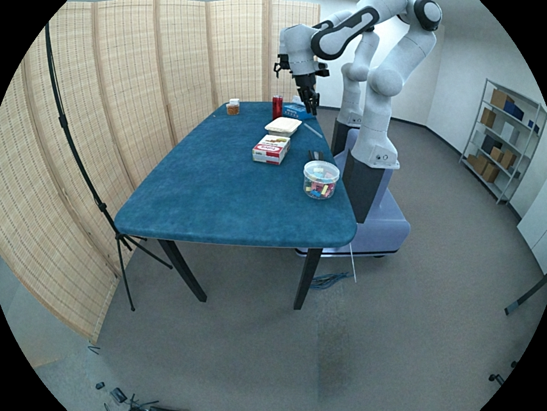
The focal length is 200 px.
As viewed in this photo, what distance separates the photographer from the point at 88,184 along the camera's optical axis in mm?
643

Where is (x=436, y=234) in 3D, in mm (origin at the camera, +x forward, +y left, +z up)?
(1389, -1479, -260)

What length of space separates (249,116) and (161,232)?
0.937m

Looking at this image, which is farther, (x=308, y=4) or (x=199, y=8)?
(x=308, y=4)

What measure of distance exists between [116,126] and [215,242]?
116.9 cm

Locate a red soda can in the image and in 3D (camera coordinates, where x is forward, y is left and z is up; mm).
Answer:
(276, 111), at (1017, -16, 518)

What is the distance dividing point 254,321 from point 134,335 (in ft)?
2.404

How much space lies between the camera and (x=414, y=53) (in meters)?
0.412

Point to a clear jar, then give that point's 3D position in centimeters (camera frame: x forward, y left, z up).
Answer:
[310, 190], at (55.3, -10.4, 4.1)

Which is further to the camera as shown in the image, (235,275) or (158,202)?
(235,275)

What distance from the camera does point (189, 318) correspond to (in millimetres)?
934

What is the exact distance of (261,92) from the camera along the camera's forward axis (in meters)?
1.716

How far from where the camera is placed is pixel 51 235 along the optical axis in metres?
0.521

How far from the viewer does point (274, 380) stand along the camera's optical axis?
70.7 centimetres

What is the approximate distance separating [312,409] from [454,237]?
72.30 inches

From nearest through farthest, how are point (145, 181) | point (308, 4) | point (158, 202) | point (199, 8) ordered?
point (158, 202) < point (145, 181) < point (199, 8) < point (308, 4)

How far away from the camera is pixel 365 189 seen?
0.812 meters

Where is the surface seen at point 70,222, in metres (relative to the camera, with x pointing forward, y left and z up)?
(0.662, 1.063, -0.091)

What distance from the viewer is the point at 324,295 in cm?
106.6
